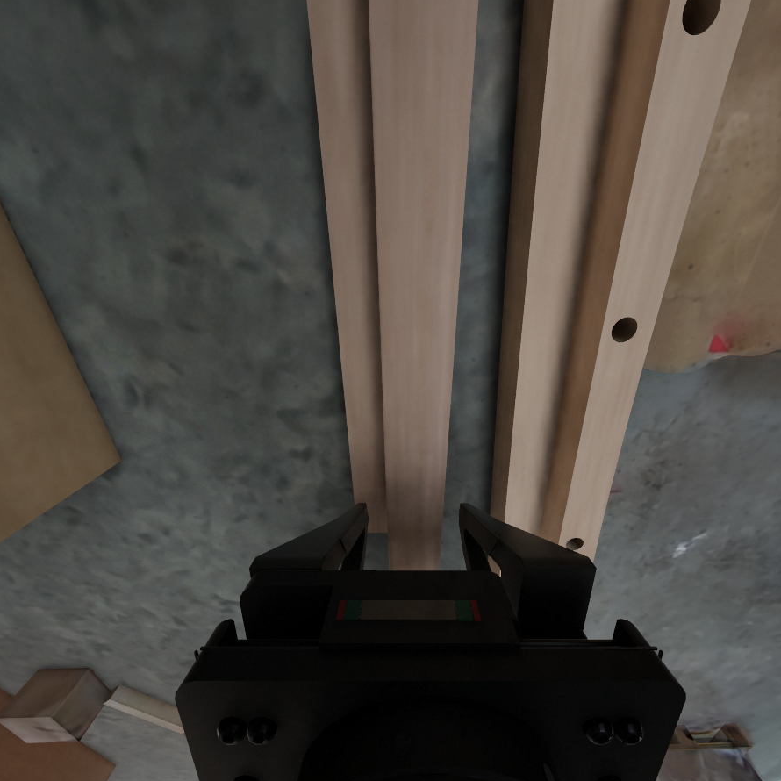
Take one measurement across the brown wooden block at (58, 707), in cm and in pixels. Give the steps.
Actual span ~ 7.4 cm
Endpoints: (28, 680), (85, 732)
Span in the image = sqrt((85 - 28)**2 + (732 - 680)**2) = 77 px
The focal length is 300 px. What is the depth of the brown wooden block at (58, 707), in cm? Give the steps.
Distance = focal length * actual span / span in the image = 300 * 7.4 / 77 = 28.8 cm
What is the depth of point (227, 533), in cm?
21.9
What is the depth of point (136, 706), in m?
0.307
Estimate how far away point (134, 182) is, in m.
0.130
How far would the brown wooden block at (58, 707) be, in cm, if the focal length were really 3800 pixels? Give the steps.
Distance = focal length * actual span / span in the image = 3800 * 7.4 / 77 = 365.2 cm
